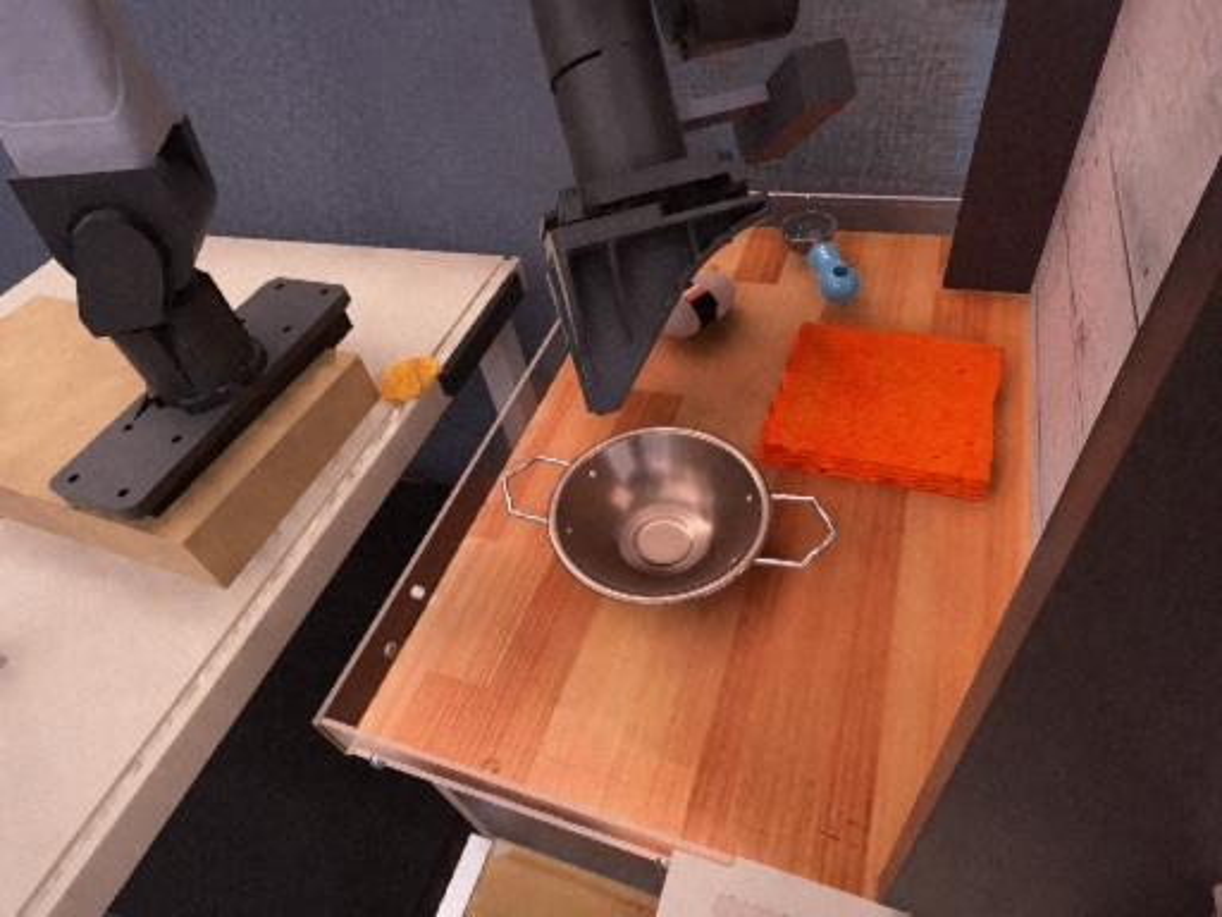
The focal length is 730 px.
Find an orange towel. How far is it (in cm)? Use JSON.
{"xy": [872, 428], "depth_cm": 36.8}
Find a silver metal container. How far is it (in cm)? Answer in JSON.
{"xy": [667, 509], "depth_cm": 36.2}
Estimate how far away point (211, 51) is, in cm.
60.4
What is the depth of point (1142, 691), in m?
0.10
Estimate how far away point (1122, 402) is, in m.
0.08
